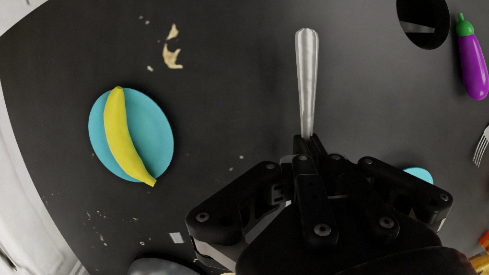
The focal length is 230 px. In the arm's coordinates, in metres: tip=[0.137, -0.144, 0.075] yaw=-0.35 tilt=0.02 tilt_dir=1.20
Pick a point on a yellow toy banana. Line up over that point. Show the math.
Yellow toy banana: pixel (117, 112)
Going straight down, the gripper lands at: (296, 128)
Error right in the picture: about -0.156 m
Error up in the picture: about 0.030 m
Picture right, in the arm's axes = (cos(yaw), sin(yaw)) = (cos(-0.35), sin(-0.35)) = (0.939, -0.343)
Picture up, in the arm's axes = (-sin(yaw), cos(yaw)) = (0.343, 0.939)
Move = error right * picture right + error up * picture up = -0.156 * (0.939, -0.343) + 0.030 * (0.343, 0.939) = (-0.136, 0.082) m
New position = tip + move = (0.137, -0.144) + (-0.136, 0.082) = (0.001, -0.062) m
Distance to move = sqrt((-0.136)^2 + 0.082^2) = 0.159 m
Already lined up (within 0.02 m)? 0.159 >= 0.02, so no
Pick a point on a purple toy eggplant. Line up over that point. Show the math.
Purple toy eggplant: pixel (475, 79)
Going straight down, the gripper lands at: (296, 128)
Error right in the picture: about 0.186 m
Error up in the picture: about 0.065 m
Picture right, in the arm's axes = (cos(yaw), sin(yaw)) = (cos(-0.35), sin(-0.35)) = (0.939, -0.343)
Picture up, in the arm's axes = (-sin(yaw), cos(yaw)) = (0.343, 0.939)
Move = error right * picture right + error up * picture up = 0.186 * (0.939, -0.343) + 0.065 * (0.343, 0.939) = (0.197, -0.003) m
New position = tip + move = (0.137, -0.144) + (0.197, -0.003) = (0.334, -0.147) m
Distance to move = sqrt(0.197^2 + (-0.003)^2) = 0.197 m
Already lined up (within 0.02 m)? 0.197 >= 0.02, so no
